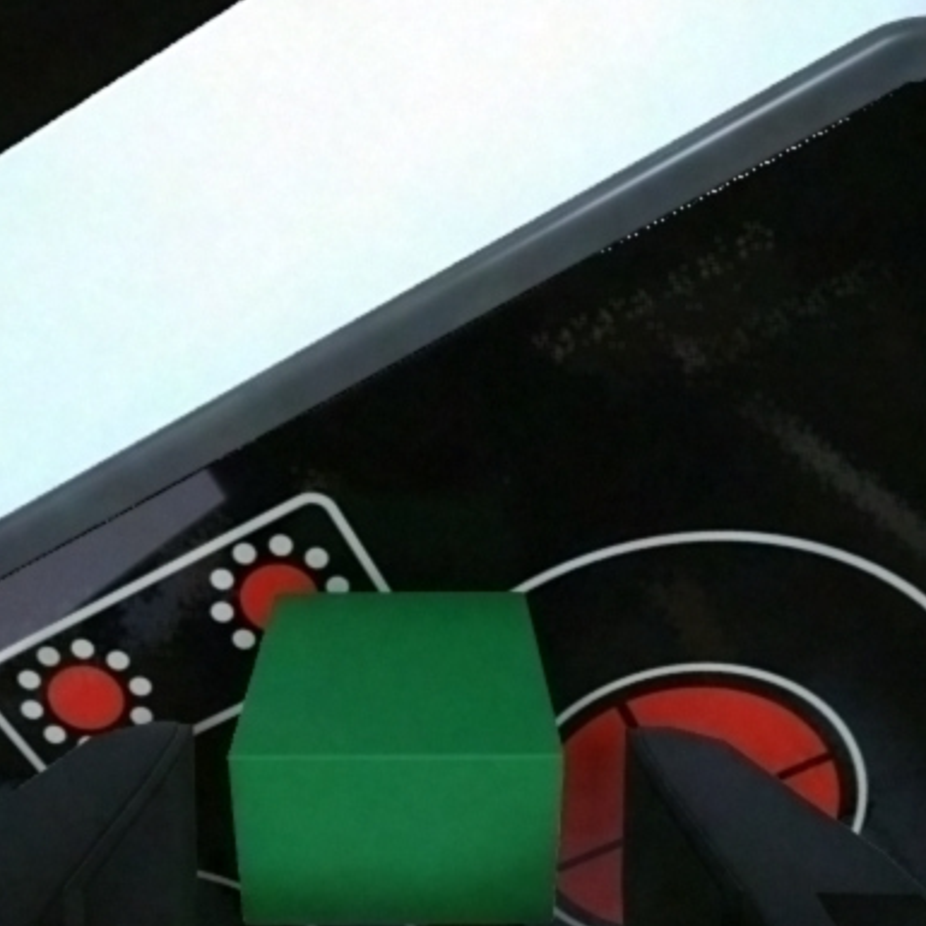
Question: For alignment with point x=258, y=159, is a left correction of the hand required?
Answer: Yes.

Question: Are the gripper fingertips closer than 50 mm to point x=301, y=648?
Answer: Yes.

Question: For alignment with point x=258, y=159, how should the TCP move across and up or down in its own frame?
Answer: 2.0 cm left / 8.1 cm up.

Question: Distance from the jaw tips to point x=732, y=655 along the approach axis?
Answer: 3.1 cm.

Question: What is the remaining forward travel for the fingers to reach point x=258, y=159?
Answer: 1.6 cm.

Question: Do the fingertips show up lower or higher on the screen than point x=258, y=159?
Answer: Lower.

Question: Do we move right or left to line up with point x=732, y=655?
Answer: Right.

